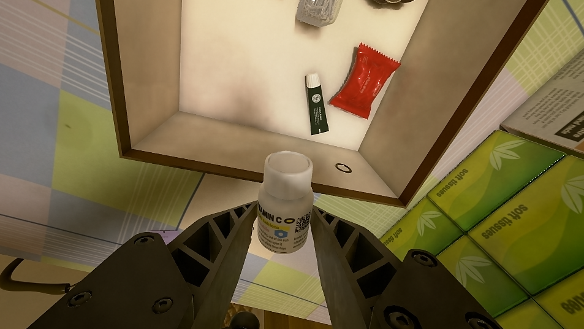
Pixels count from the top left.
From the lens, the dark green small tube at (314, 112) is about 25.6 cm away.
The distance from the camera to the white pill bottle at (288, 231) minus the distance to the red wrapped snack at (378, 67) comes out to -12.8 cm.
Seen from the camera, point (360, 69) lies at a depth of 22.7 cm.
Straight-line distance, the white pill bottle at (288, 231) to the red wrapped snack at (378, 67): 20.9 cm.
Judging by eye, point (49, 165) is 26.3 cm from the camera.
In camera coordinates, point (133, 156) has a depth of 15.0 cm.
